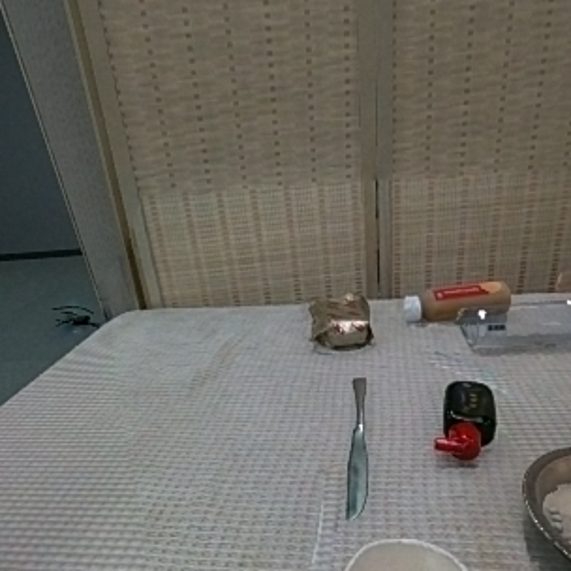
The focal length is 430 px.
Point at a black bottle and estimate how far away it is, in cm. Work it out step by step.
Pixel: (472, 401)
Edges: (443, 414), (495, 414)
Apparent size = 495 - 443 = 52 px
Real size ~ 4.9 cm
Depth = focal length * real size / apparent size = 430 * 4.9 / 52 = 40.5 cm
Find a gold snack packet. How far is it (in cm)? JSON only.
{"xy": [348, 335], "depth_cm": 62.4}
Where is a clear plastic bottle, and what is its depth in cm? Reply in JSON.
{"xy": [540, 325], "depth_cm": 56.5}
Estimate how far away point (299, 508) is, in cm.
37.9
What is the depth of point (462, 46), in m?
0.73
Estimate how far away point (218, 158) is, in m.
0.77
